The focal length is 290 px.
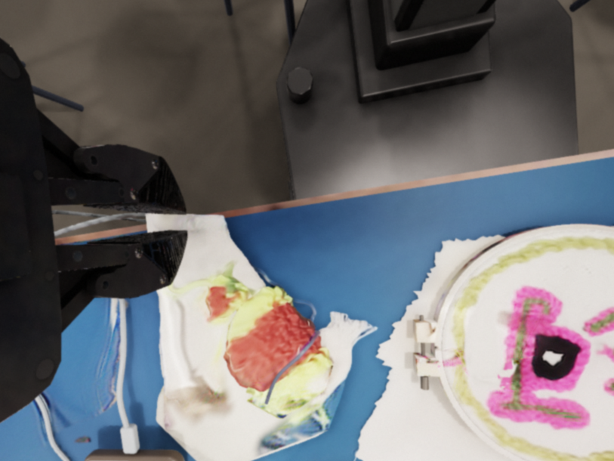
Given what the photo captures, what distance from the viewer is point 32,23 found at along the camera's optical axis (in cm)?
92.1

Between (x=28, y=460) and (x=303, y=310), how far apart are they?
0.916 feet

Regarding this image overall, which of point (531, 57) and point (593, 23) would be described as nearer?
point (531, 57)

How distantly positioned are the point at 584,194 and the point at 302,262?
18.6cm

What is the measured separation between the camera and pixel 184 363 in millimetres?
205

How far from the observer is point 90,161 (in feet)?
0.312

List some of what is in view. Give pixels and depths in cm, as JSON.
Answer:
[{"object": "embroidery hoop", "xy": [574, 315], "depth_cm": 18.6}, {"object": "white charging cable", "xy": [122, 314], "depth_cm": 18.8}]

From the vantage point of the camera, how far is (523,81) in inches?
25.29

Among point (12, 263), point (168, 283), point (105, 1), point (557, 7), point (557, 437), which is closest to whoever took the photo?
point (12, 263)

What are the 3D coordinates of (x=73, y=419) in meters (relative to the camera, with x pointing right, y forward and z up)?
(-0.197, 0.210, -0.159)

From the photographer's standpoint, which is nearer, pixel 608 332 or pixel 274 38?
pixel 608 332

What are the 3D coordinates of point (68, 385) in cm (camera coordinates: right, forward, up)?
(-19.9, 20.9, -12.9)

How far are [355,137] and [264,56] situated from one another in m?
0.500

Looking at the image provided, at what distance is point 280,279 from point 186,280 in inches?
2.80

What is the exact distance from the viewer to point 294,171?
64.7cm

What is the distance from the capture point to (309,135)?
645 millimetres

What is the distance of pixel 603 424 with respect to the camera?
0.180m

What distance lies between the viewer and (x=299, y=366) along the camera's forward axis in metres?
0.200
